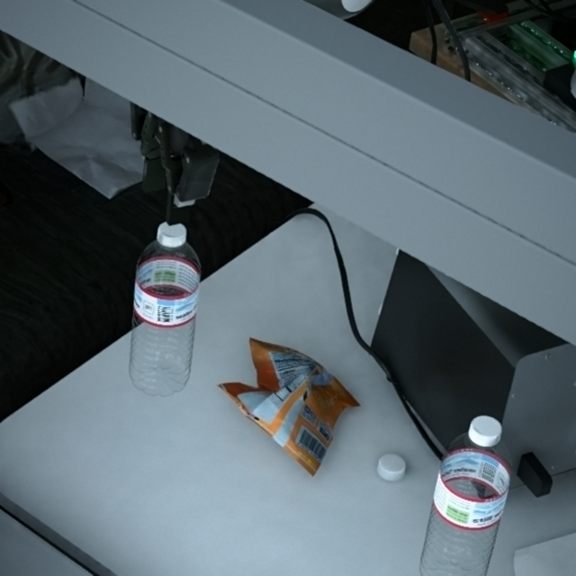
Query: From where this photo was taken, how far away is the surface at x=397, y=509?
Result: 5.7 ft.
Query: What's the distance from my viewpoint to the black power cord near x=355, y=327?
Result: 6.1 ft.
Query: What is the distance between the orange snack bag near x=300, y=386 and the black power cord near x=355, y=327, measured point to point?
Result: 0.4 ft.
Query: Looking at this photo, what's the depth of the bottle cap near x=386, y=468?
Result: 5.7 ft.
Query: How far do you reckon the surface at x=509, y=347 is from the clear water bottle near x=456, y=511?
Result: 0.5 ft.
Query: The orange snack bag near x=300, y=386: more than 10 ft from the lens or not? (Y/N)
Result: N.
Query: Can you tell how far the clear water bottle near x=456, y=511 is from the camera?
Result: 5.1 ft.
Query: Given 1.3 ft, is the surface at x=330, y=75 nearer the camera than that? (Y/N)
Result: N.
